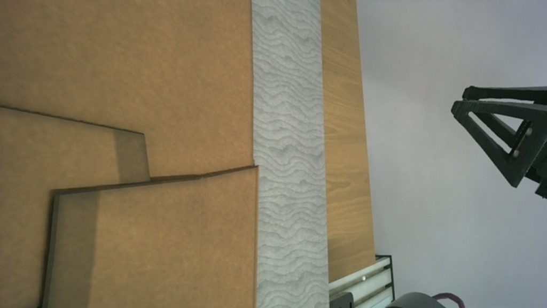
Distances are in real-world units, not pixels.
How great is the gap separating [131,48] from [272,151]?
0.514 ft

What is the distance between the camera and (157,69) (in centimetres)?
29.9

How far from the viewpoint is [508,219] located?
760mm

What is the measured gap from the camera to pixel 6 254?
0.209 metres

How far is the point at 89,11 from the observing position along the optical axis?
26.1cm

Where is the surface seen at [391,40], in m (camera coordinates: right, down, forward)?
(0.198, -0.189, 0.860)

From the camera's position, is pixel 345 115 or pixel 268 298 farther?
pixel 345 115

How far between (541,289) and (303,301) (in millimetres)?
478

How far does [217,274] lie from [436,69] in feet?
2.024

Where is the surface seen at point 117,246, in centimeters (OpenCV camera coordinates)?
(-7.6, 4.5, 25.2)

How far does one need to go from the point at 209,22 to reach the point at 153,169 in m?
0.115

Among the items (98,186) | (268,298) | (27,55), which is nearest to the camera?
(27,55)

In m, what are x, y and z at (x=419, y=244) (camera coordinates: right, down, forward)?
(0.235, 0.145, 0.829)

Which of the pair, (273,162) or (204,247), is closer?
(204,247)

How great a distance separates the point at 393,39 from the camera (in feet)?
2.816

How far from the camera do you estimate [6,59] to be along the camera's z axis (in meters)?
0.221

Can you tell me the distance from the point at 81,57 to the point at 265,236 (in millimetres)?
194

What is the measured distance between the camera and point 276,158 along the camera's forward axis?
41.3 centimetres

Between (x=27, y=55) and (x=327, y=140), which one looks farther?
(x=327, y=140)

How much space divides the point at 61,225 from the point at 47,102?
57 millimetres

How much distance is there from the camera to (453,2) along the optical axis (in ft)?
2.652

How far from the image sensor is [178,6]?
320mm

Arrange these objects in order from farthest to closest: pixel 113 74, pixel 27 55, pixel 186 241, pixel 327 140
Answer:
pixel 327 140, pixel 186 241, pixel 113 74, pixel 27 55
